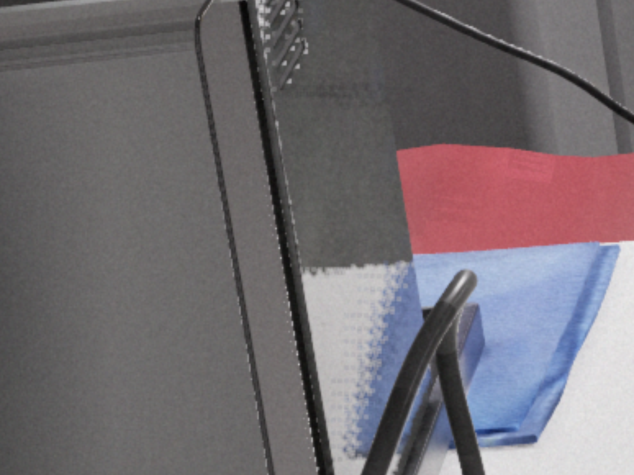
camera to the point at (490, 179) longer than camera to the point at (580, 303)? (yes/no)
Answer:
Yes.
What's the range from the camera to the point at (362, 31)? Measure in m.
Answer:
1.52 m.
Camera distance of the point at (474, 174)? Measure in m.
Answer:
3.16 m.
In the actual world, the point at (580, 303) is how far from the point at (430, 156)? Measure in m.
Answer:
1.49 m.
